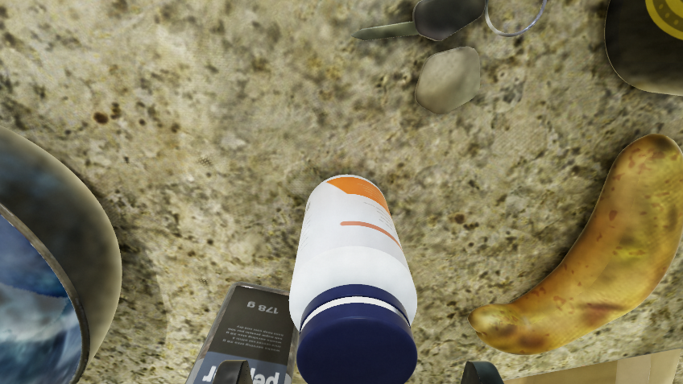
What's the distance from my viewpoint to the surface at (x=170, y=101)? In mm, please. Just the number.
163
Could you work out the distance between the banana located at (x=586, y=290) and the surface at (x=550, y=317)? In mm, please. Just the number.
27
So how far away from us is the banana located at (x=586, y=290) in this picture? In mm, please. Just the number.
188
